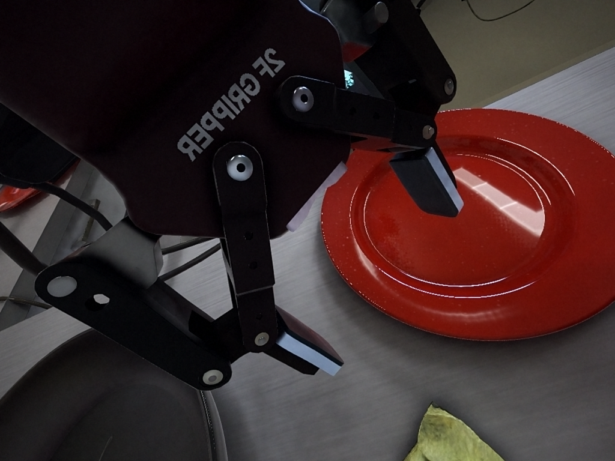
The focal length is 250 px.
<question>Can you tell me which is farther away, the spot at (393, 222) or the spot at (322, 420)?</question>
<answer>The farther one is the spot at (393, 222).</answer>
<question>When you look at this picture and think about how far things are from the camera, which would you say is nearer, the spot at (104, 420) or the spot at (15, 167)?</question>
<answer>The spot at (15, 167).</answer>
<question>Looking at this photo, what's the depth of the spot at (287, 84)?</question>
<answer>Close to 68 millimeters.</answer>
<question>How far does the camera sit from the spot at (483, 176)?</question>
<answer>It's 263 millimeters away.</answer>
<question>Give me the range from the camera to the spot at (387, 380).</question>
<answer>203 millimeters or so.</answer>
